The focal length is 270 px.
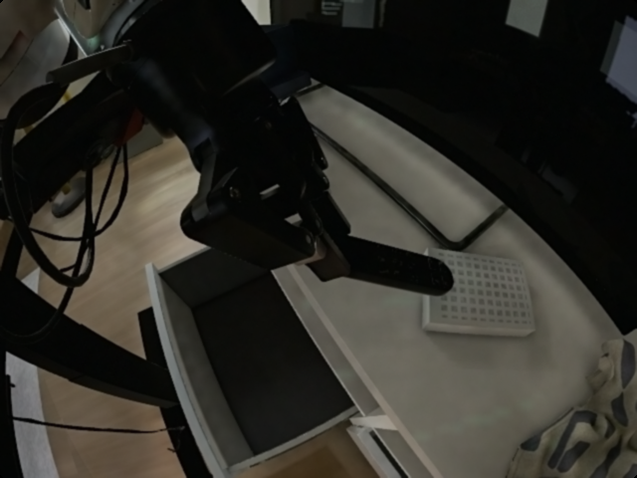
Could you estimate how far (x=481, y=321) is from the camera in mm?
219

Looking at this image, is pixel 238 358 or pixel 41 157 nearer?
pixel 41 157

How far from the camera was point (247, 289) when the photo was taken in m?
0.799

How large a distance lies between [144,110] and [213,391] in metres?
0.638

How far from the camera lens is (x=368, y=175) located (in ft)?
1.200

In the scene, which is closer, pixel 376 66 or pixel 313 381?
pixel 376 66

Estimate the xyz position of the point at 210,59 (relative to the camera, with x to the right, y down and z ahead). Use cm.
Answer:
(-4.2, -6.9, 8.4)

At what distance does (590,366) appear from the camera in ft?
0.597

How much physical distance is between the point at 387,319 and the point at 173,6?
27.5 cm

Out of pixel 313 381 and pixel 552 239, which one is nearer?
pixel 552 239

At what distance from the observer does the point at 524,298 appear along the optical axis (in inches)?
8.98

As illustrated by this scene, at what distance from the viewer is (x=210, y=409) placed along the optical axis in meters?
0.459

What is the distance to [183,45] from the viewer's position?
0.253 ft

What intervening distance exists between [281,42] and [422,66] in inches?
12.97

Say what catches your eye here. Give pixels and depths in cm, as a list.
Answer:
- black remote [431, 279]: 18.9 cm
- dark blue box [302, 81]: 53.7 cm

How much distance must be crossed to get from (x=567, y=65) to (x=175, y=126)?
32.7 centimetres

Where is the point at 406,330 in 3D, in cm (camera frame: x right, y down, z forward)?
(8.4, 8.7, 24.1)

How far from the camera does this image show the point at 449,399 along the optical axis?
0.196 meters
